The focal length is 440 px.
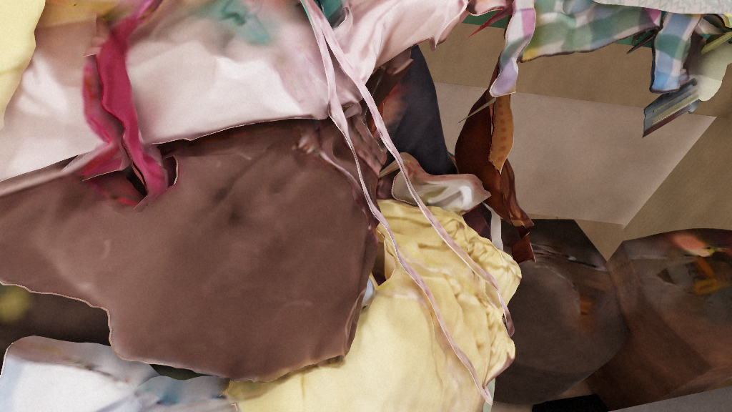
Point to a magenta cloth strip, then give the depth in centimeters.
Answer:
[121, 109], 25.1 centimeters

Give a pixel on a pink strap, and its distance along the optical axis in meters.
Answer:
(341, 123), 0.307 meters

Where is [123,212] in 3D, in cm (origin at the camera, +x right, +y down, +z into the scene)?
(-14.9, 0.4, 27.0)

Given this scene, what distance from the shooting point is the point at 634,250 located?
93.4 centimetres

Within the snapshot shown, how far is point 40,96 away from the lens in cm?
23.6

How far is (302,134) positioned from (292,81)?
0.122 feet

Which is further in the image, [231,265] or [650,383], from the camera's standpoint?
[650,383]

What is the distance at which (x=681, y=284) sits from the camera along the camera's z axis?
867mm

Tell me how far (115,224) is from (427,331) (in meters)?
0.255

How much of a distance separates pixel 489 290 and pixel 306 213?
257 millimetres

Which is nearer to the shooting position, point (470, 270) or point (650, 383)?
point (470, 270)

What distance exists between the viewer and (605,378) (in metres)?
1.040

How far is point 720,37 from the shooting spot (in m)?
0.421

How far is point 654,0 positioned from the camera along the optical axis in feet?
1.275

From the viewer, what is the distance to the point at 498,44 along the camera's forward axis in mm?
1047

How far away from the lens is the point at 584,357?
88.8cm

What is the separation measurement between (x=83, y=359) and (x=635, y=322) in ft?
3.229

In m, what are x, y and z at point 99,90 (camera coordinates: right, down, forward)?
(-0.152, -0.066, 0.252)

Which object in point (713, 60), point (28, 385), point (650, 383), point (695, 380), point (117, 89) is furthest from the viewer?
point (650, 383)
